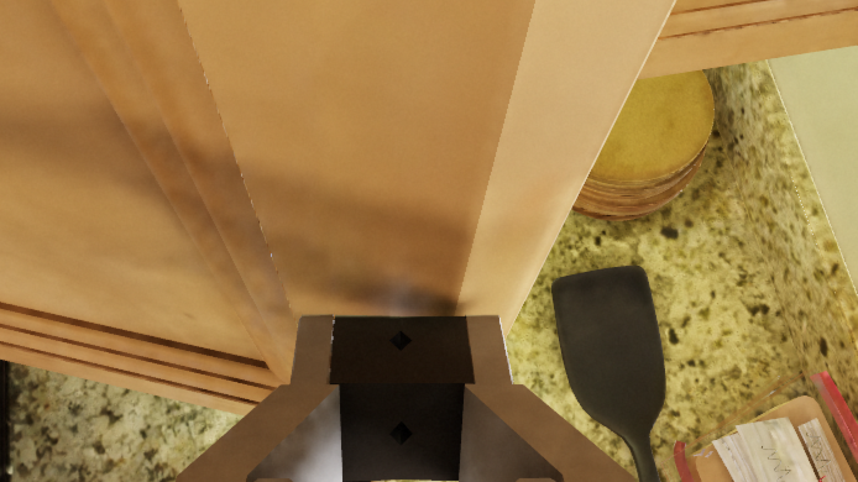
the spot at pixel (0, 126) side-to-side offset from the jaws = 5.9 cm left
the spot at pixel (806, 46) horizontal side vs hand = right
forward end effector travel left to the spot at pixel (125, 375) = 10.5 cm
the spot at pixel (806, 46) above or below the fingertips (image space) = above
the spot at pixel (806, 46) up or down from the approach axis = down
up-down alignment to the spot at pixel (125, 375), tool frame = 9.7 cm down
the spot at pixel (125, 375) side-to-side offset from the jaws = 8.4 cm left
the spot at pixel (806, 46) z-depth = 34.1 cm
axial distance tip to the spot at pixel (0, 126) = 1.4 cm
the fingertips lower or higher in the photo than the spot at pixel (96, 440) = higher
